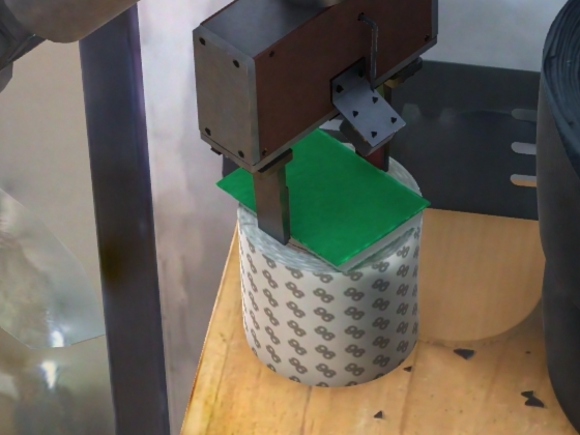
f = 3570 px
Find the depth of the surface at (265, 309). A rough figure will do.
7 ft
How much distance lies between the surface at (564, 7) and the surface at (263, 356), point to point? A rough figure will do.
1 ft
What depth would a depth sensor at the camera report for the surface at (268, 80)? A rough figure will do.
6 ft
